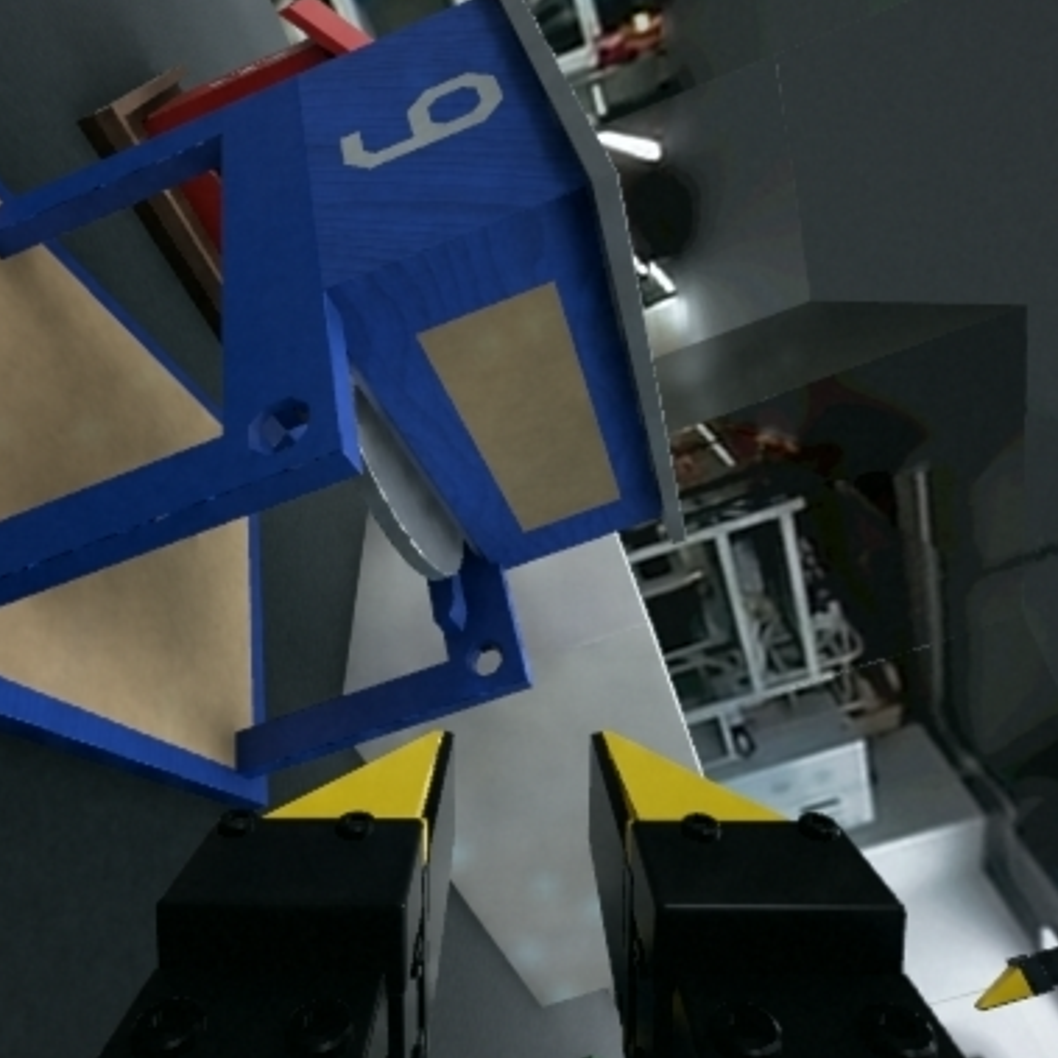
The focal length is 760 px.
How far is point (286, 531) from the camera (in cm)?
35.6
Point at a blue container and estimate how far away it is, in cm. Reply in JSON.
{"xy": [459, 263], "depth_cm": 15.3}
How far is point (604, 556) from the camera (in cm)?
37.2
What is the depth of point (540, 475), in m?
0.217
